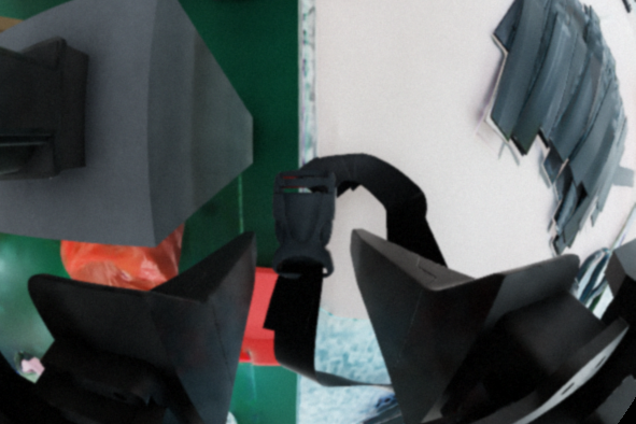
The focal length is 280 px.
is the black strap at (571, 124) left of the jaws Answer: No
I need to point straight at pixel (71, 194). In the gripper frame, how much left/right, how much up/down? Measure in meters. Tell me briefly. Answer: You'd move 0.121 m left and 0.015 m up.
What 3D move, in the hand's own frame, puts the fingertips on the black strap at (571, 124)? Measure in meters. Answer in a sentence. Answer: The gripper should go 0.185 m right, 0.058 m up and 0.023 m forward.
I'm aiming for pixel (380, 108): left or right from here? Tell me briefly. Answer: In this image, pixel (380, 108) sits on the gripper's right.
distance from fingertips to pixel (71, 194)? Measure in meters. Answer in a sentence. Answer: The straight-line distance between the gripper tips and pixel (71, 194) is 0.123 m.
